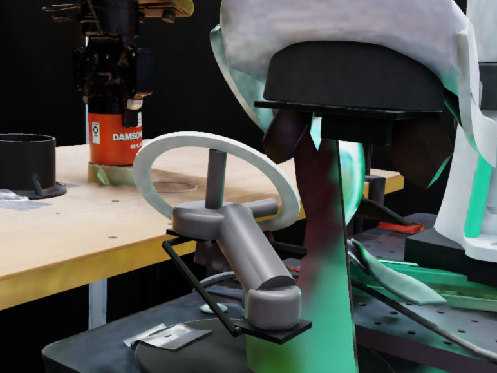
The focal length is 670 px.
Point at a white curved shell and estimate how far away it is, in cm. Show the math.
Pixel: (313, 36)
Edges: (211, 45), (482, 91)
Apparent span = sqrt((482 - 211)^2 + (91 - 45)^2) = 275 px
Actual span: about 17.8 cm
Distance = focal length * actual span / apparent span = 670 * 17.8 / 275 = 43.4 cm
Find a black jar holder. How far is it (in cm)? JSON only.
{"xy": [28, 162], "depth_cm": 79.4}
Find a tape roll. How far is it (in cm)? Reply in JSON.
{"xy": [105, 172], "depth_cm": 90.7}
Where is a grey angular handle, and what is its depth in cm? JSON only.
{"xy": [271, 282], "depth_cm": 32.4}
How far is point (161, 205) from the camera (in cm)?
42.0
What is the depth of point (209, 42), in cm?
143.7
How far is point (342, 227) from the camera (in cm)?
39.3
